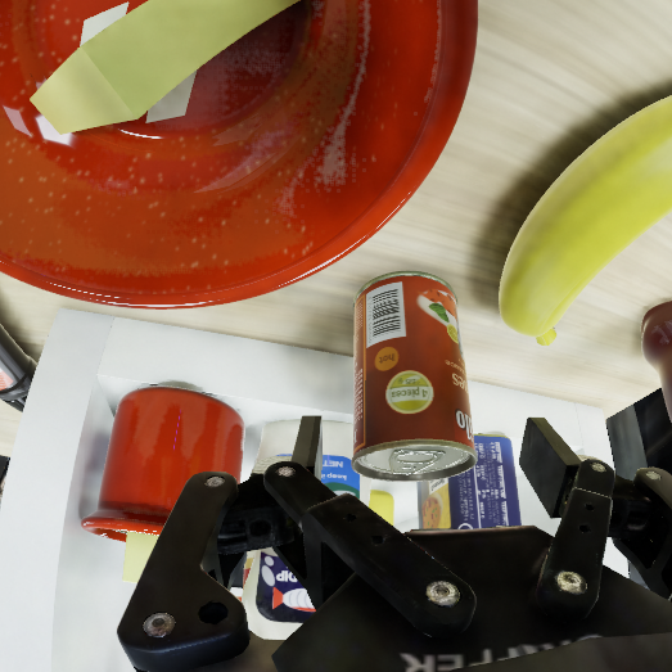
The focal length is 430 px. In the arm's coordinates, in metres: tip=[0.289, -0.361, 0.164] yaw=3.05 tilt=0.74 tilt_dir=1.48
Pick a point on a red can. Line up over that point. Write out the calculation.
Red can: pixel (401, 353)
Going straight down, the gripper lands at: (411, 288)
Error right in the image ≈ -0.008 m
Error up in the image ≈ 0.007 m, after correcting for the viewing angle (in raw pixels, the point is below the landing spot)
Image right, in the arm's axes = (cos(yaw), sin(yaw)) = (cos(3.05), sin(3.05)) = (-0.996, 0.091)
Image up, in the arm's axes = (-sin(yaw), cos(yaw)) = (-0.091, -0.996)
Move = error right × image right + error up × image up = -0.008 × (-0.996, 0.091) + 0.007 × (-0.091, -0.996) = (0.007, -0.008) m
Target = tip + move = (0.289, -0.361) + (0.007, -0.008) = (0.296, -0.369) m
Length of the move = √(0.007² + (-0.008)²) = 0.011 m
Lined up already (within 0.02 m)? 0.011 < 0.02, so yes
